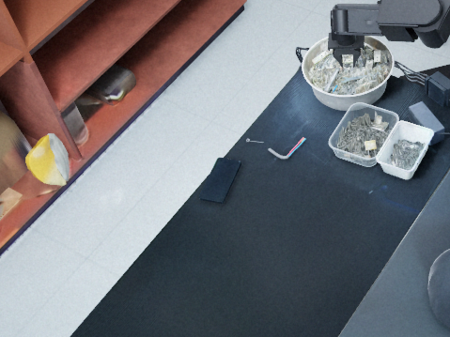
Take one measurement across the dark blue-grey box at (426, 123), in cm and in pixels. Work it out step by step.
Physical size ≈ 13.8 cm
Edge pixels: (411, 105), (441, 140)
Size in pixels = sqrt((441 - 411)^2 + (140 - 105)^2) = 46 px
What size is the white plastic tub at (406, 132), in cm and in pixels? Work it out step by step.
Physical size ≈ 16.7 cm
Edge pixels: (389, 173), (417, 124)
Size in pixels = sqrt((417 - 389)^2 + (173 - 124)^2) = 56 px
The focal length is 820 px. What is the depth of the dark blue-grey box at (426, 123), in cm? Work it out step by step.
Distance = focal length * physical size / size in pixels = 820 * 13.8 / 46 = 246.0 cm
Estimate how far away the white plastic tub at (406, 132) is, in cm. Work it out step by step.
Distance = focal length * physical size / size in pixels = 820 * 16.7 / 56 = 244.5 cm
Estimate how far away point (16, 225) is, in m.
3.173
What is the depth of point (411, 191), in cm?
227.7
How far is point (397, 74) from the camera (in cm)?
359.4
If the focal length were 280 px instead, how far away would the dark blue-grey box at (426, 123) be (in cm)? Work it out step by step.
Distance = focal length * physical size / size in pixels = 280 * 13.8 / 46 = 84.0 cm
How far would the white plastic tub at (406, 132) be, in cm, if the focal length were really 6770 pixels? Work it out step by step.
Distance = focal length * physical size / size in pixels = 6770 * 16.7 / 56 = 2018.9 cm
